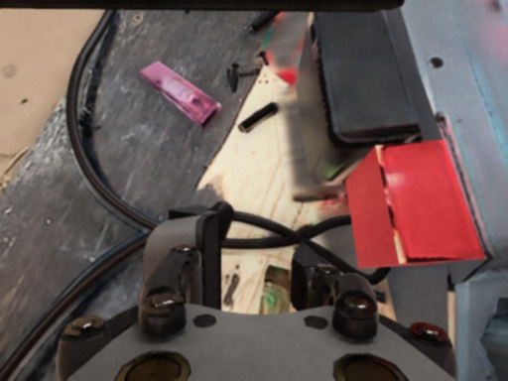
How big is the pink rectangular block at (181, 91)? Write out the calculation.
Actual span ≈ 6.4 cm
Opposite edges: (150, 65), (214, 118)
Span in the image = √((214 - 150)² + (118 - 65)²) = 83 px
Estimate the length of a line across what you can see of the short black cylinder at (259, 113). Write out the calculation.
Actual span ≈ 2.9 cm
Opposite edges: (242, 126), (274, 104)
Span in the image = √((274 - 242)² + (126 - 104)²) = 39 px
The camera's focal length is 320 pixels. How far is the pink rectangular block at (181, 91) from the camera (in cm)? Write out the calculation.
Distance from the camera = focal length × actual span / span in the image = 320 × 6.4 / 83 = 24.7 cm
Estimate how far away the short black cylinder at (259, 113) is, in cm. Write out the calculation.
Distance from the camera = focal length × actual span / span in the image = 320 × 2.9 / 39 = 23.8 cm
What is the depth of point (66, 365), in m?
0.068
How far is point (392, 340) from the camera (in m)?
0.068
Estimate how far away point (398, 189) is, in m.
0.127
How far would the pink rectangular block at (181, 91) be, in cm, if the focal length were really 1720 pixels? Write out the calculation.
Distance from the camera = focal length × actual span / span in the image = 1720 × 6.4 / 83 = 132.6 cm
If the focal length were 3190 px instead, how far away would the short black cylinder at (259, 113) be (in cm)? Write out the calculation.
Distance from the camera = focal length × actual span / span in the image = 3190 × 2.9 / 39 = 237.2 cm
